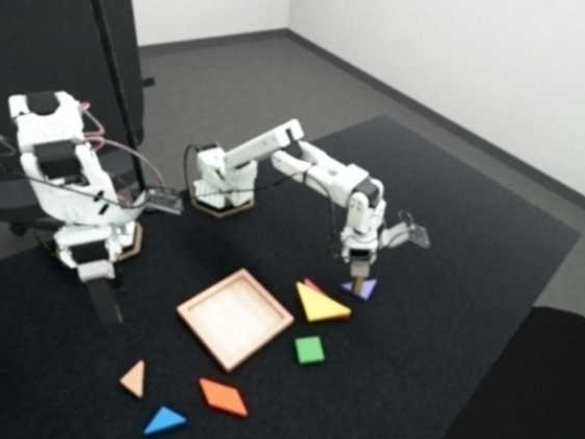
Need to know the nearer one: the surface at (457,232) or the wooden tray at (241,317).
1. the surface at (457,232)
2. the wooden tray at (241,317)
2.

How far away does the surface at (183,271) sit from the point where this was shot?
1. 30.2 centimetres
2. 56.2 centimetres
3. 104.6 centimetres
2.

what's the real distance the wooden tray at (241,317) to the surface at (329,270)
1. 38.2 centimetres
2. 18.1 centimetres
2.

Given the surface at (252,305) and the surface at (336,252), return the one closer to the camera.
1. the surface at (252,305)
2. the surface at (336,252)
1.

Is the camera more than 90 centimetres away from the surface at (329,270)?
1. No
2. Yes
1.

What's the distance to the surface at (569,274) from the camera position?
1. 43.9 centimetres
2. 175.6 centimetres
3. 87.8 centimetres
2.

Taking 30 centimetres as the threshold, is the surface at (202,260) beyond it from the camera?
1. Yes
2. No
1.

